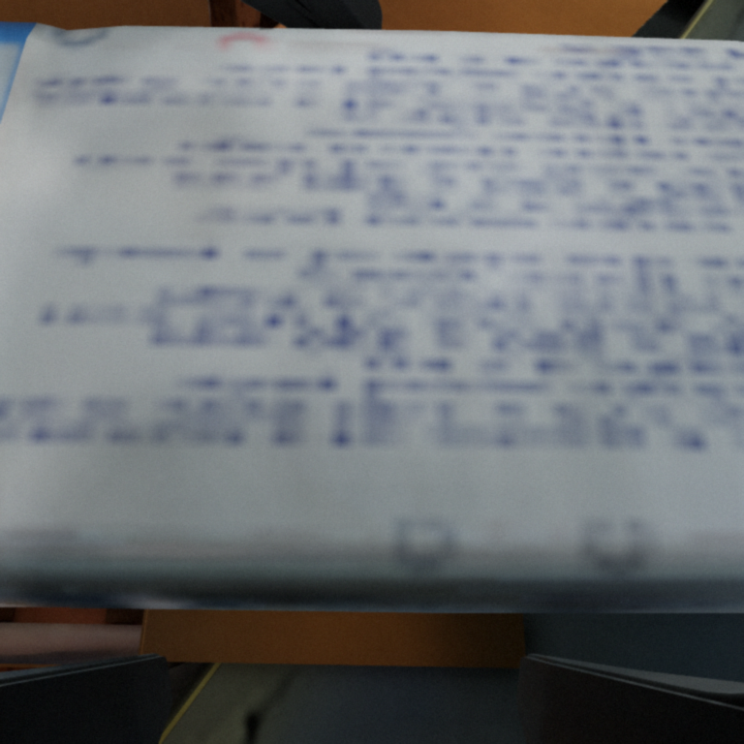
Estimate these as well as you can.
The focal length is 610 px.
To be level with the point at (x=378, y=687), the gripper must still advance 6.8 centimetres.
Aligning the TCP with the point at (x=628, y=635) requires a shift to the right.
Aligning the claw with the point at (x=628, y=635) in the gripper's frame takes 9.4 centimetres to the right and 6.7 centimetres down.
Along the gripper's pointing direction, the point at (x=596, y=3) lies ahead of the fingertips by 29.1 centimetres.
